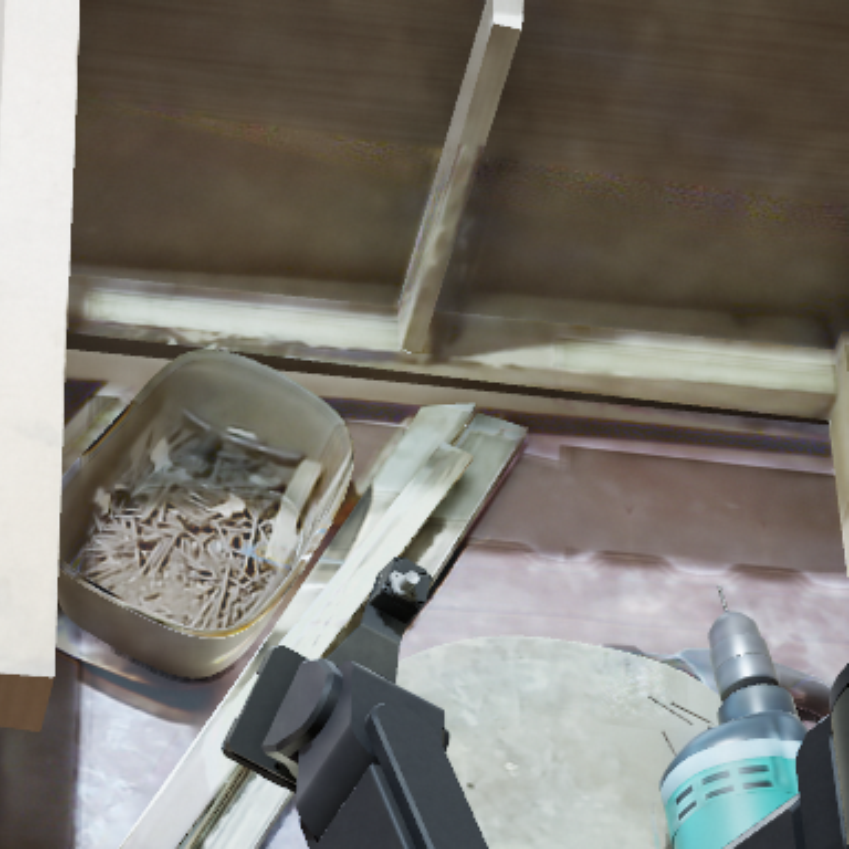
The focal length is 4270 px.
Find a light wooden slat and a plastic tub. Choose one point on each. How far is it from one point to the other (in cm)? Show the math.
Light wooden slat: at (383, 547), depth ~ 266.6 cm
Plastic tub: at (169, 412), depth ~ 269.9 cm
Difference across the image ~ 15.9 cm
Depth difference = 269.9 - 266.6 = 3.3 cm
Straight-line distance = sqrt(difference across the image**2 + depth difference**2) = sqrt(15.9**2 + 3.3**2) = 16.2 cm
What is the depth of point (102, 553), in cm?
265.2
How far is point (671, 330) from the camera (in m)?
2.776
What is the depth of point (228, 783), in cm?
253.3
